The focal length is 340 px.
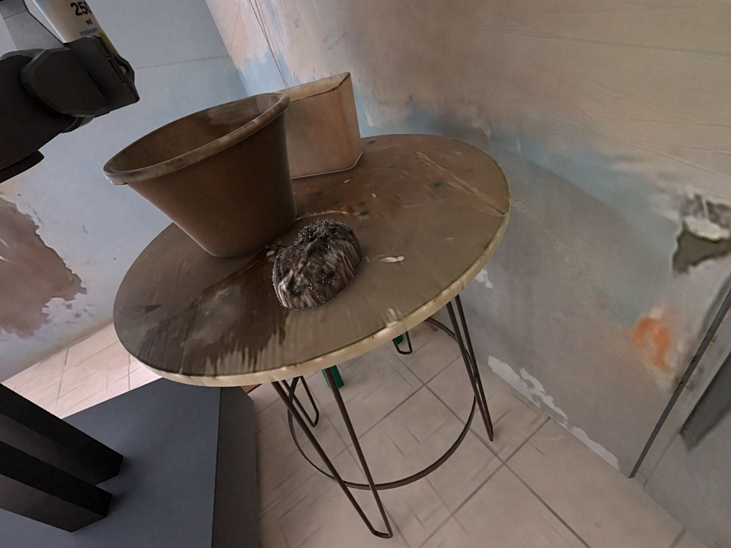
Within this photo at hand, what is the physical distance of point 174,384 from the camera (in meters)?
1.028

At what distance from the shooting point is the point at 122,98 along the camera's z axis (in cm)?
37.5

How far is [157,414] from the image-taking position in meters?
0.957

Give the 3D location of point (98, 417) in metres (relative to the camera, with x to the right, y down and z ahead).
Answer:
(-0.797, 0.427, 1.010)

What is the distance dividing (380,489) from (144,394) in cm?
79.0

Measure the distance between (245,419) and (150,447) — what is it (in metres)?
0.247

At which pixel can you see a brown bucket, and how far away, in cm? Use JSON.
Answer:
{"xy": [223, 163], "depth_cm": 37.4}

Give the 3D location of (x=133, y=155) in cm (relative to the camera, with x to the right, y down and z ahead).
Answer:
(-31.1, -15.9, 45.5)

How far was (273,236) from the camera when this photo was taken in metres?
0.485

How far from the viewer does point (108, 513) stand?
0.776m

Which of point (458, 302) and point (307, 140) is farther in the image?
point (458, 302)

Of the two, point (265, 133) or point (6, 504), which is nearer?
point (265, 133)

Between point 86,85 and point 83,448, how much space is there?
830 mm

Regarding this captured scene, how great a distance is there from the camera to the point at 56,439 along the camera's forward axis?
730 millimetres

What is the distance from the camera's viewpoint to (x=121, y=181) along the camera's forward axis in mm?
365

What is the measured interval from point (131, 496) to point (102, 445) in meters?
0.146

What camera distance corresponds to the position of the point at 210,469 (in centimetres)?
79.2

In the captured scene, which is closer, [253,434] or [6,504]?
[6,504]
